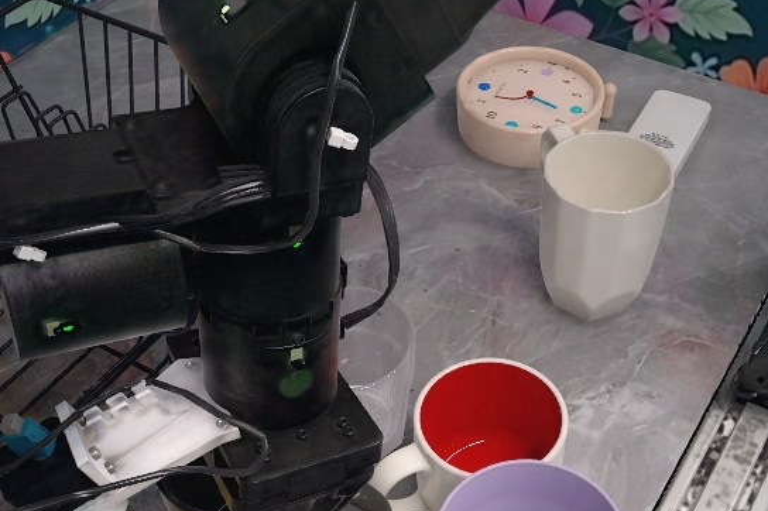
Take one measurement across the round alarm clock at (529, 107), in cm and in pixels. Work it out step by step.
Actual size ≈ 13.6 cm
Edge pixels: (457, 107), (612, 107)
Size in the image = 612 − 457 = 155 px
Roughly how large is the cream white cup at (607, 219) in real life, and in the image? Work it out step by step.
Actual size ≈ 12.6 cm
Edge pixels: (607, 131), (607, 316)
Size in the image = 316 − 131 = 185 px
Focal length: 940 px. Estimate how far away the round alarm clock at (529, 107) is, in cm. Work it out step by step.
Depth = focal length × actual size / size in the image = 940 × 13.6 / 155 = 82.5 cm
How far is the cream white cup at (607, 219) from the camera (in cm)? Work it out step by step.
Depth = focal length × actual size / size in the image = 940 × 12.6 / 185 = 64.0 cm
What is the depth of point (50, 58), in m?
0.889
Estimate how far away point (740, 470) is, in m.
0.594
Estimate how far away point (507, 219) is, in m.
0.745
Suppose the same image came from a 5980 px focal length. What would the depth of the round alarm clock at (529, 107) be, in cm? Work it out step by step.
Depth = focal length × actual size / size in the image = 5980 × 13.6 / 155 = 524.7 cm
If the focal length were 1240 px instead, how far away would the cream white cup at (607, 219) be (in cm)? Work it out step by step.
Depth = focal length × actual size / size in the image = 1240 × 12.6 / 185 = 84.5 cm
